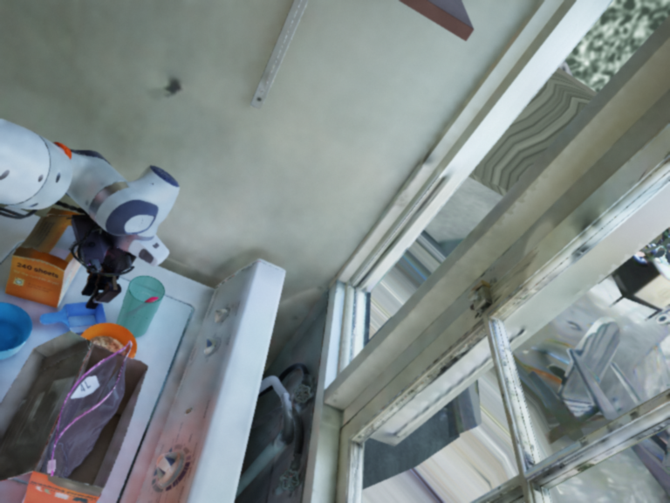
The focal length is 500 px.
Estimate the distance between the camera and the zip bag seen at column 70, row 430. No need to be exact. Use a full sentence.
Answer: The range from the camera to the zip bag seen at column 70, row 430 is 79 centimeters.
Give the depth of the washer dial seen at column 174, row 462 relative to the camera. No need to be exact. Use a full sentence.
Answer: The estimated depth of the washer dial seen at column 174, row 462 from the camera is 92 centimeters.
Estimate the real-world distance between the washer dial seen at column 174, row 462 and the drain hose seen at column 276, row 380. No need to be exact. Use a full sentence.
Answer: The washer dial seen at column 174, row 462 and the drain hose seen at column 276, row 380 are 38 centimeters apart.
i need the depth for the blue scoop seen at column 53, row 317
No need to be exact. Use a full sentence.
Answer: The depth of the blue scoop seen at column 53, row 317 is 108 centimeters.
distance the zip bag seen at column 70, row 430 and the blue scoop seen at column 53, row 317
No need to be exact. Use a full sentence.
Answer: The 3D distance between the zip bag seen at column 70, row 430 and the blue scoop seen at column 53, row 317 comes to 37 centimeters.
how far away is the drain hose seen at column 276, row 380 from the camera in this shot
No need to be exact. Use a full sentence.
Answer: The drain hose seen at column 276, row 380 lies at roughly 126 centimeters from the camera.
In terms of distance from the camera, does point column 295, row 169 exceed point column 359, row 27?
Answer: Yes
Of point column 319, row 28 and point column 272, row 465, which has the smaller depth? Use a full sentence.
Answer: In this photo, of point column 319, row 28 and point column 272, row 465, the one closer to the camera is point column 319, row 28.
